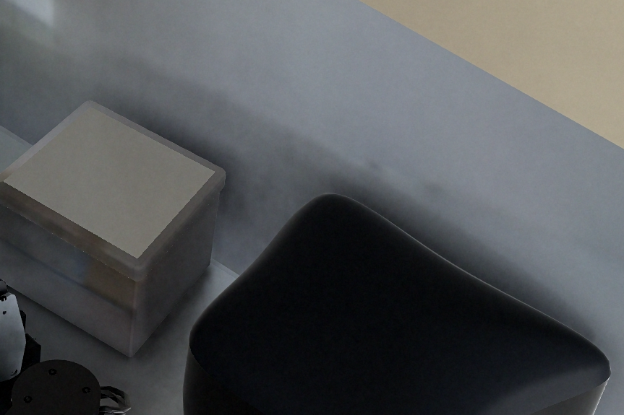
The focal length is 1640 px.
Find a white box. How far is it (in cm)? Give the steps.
Position in the image: (84, 191)
Opposite edges: (10, 165), (199, 276)
Apparent size = √((199 − 10)² + (276 − 165)²) = 219 px
Physical size ≈ 18.4 cm
Distance from the camera = focal length × physical size / apparent size = 1640 × 18.4 / 219 = 137.8 cm
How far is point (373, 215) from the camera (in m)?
1.23
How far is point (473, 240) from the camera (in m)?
1.23
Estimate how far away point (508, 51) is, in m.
1.11
